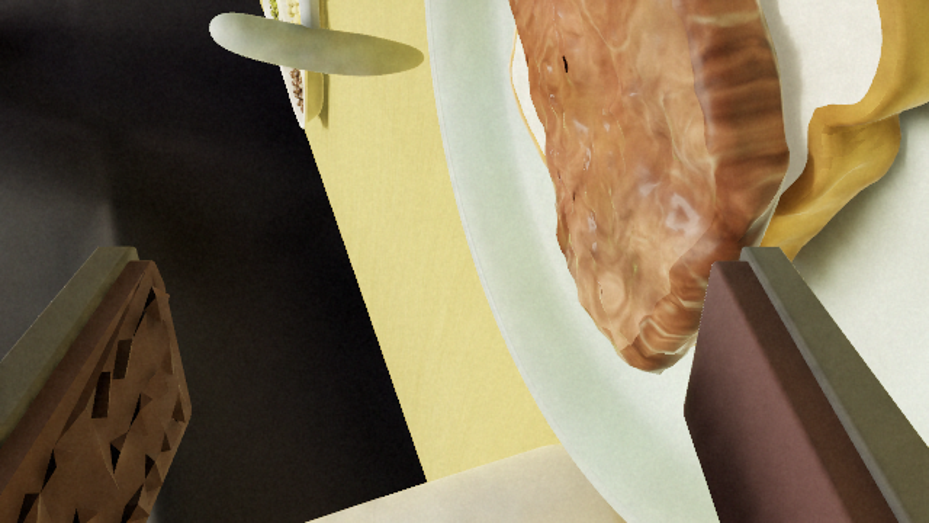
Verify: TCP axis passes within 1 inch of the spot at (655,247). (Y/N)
N

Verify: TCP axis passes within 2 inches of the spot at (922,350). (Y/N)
N

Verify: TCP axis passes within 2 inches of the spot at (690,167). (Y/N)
Y

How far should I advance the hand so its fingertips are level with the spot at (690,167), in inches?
2.2

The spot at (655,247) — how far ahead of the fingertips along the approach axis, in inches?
2.4

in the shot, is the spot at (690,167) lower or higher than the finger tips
higher

